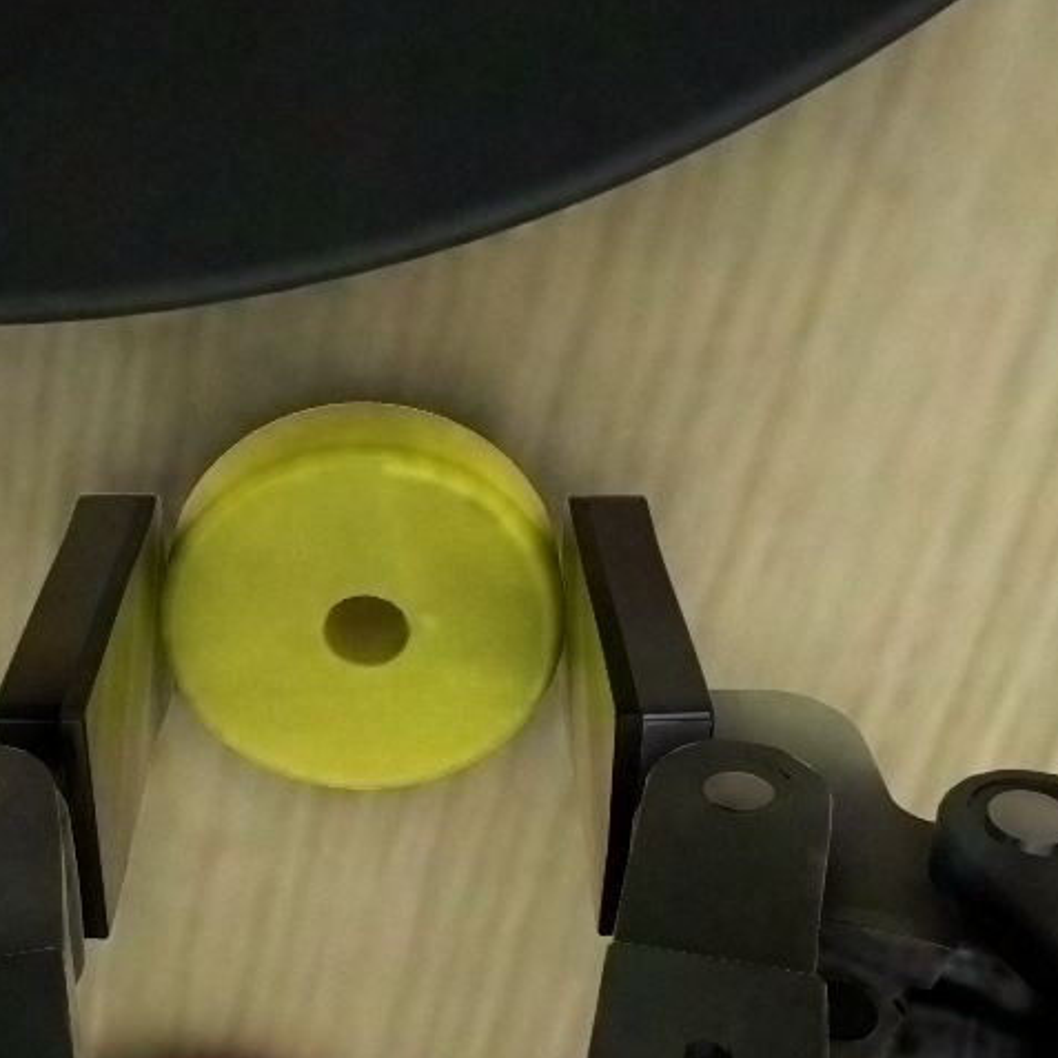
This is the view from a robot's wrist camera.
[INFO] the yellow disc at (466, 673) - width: 35 millimeters
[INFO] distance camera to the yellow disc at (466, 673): 154 millimeters
